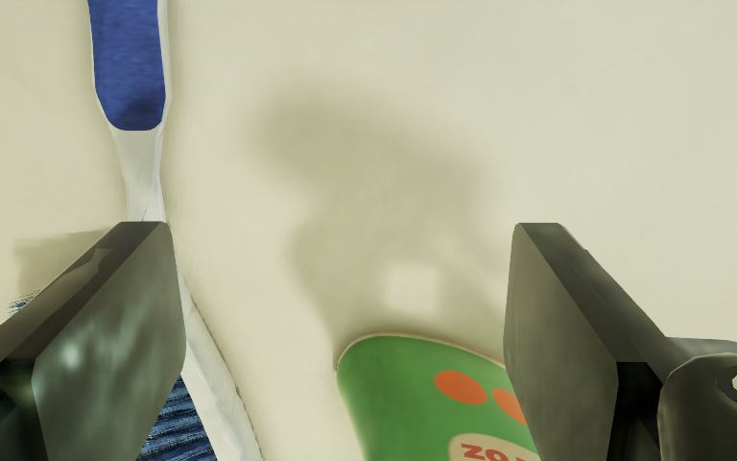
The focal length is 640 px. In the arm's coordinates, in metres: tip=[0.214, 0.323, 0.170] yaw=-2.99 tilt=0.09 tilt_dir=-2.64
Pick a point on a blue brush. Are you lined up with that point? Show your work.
Blue brush: at (114, 31)
Going straight down, the gripper lands at: (321, 114)
Error right in the image ≈ -0.069 m
Error up in the image ≈ 0.032 m
Image right, in the arm's axes = (cos(yaw), sin(yaw)) = (cos(-2.99), sin(-2.99)) = (-0.989, -0.151)
Image up, in the arm's axes = (-sin(yaw), cos(yaw)) = (0.151, -0.989)
Move = error right * image right + error up * image up = -0.069 * (-0.989, -0.151) + 0.032 * (0.151, -0.989) = (0.073, -0.021) m
Goal = tip + move = (0.214, 0.323) + (0.073, -0.021) = (0.287, 0.302) m
Distance to move = sqrt(0.073^2 + (-0.021)^2) = 0.076 m
Lined up (within 0.02 m)? 0.076 >= 0.02, so no
